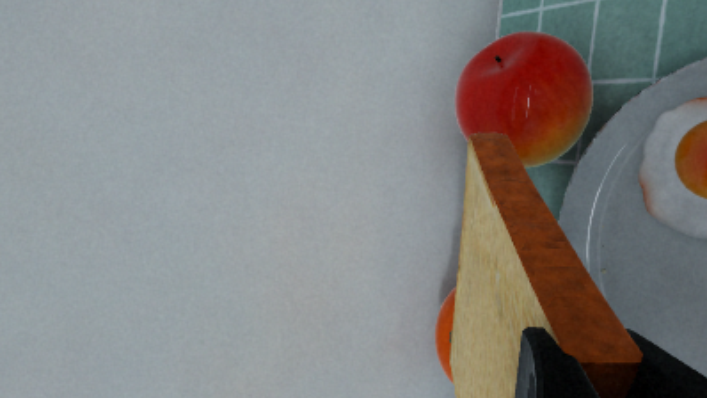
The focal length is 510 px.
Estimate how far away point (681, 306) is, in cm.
25.1
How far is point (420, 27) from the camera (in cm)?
31.8
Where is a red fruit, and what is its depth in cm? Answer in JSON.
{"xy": [516, 77], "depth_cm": 25.2}
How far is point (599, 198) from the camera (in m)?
0.280
